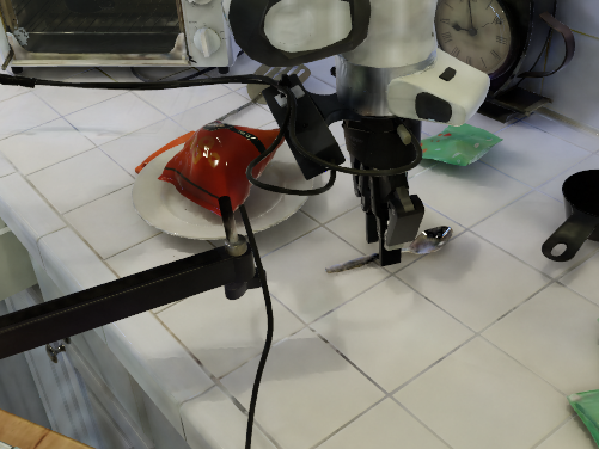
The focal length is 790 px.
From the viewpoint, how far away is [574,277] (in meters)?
0.788

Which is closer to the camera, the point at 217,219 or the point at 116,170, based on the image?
the point at 217,219

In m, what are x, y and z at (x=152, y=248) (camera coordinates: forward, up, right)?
(0.859, -0.027, -0.161)

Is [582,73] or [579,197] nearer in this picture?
[579,197]

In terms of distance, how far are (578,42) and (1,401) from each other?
122.3 cm

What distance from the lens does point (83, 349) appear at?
992 mm

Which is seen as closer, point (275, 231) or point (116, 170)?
point (275, 231)

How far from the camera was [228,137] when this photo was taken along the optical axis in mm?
872

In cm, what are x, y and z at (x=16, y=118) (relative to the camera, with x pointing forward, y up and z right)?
(111.5, 15.2, -40.7)

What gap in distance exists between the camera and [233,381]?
702 millimetres

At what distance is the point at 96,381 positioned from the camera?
1011mm

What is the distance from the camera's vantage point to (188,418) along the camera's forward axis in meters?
0.675

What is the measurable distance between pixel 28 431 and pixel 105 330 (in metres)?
0.149

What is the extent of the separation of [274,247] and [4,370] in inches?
34.64

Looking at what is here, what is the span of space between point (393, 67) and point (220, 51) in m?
0.551

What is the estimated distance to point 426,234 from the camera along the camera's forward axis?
842mm

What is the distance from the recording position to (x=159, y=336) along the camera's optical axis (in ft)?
2.464
